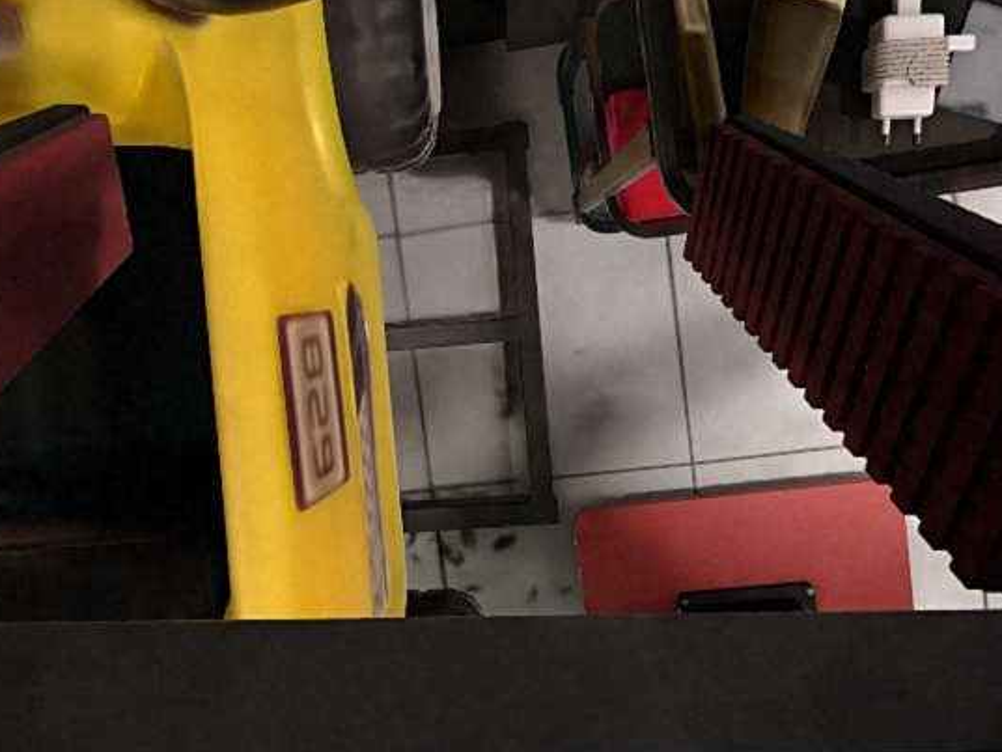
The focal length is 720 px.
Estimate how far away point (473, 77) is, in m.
1.082
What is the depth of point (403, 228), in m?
1.110
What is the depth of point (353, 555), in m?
0.333
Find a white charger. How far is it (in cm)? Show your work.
Location: (898, 55)
Endpoints: (867, 39), (945, 83)
Span in the image = sqrt((945 - 867)^2 + (83 - 39)^2) = 90 px
Real span ≈ 5.3 cm
Distance = focal length * real span / span in the image = 720 * 5.3 / 90 = 42.4 cm
